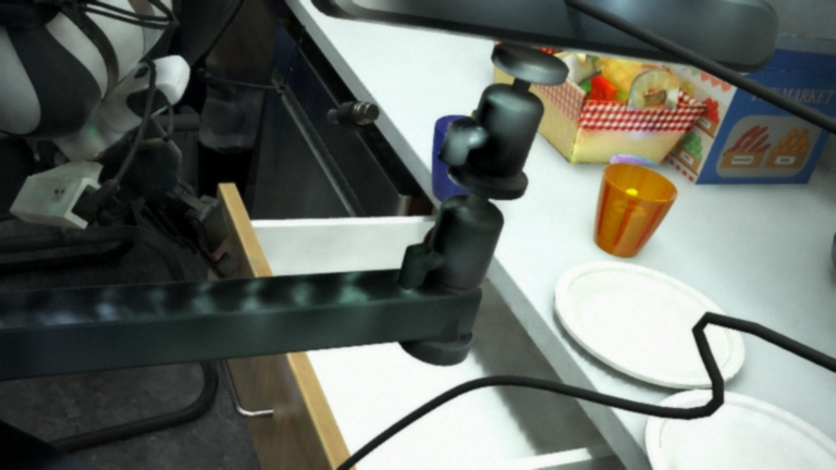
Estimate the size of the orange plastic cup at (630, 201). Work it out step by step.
True size ≈ 10.2 cm
Endpoints: (605, 252), (647, 168)
Apparent size = sqrt((647 - 605)^2 + (252 - 168)^2) = 94 px
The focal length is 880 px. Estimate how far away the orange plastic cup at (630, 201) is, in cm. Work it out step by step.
Distance = focal length * true size / apparent size = 880 * 10.2 / 94 = 95.5 cm
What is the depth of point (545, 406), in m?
0.95
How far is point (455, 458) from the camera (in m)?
0.86
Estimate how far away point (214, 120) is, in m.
2.24
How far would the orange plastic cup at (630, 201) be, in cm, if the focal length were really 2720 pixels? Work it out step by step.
Distance = focal length * true size / apparent size = 2720 * 10.2 / 94 = 295.1 cm
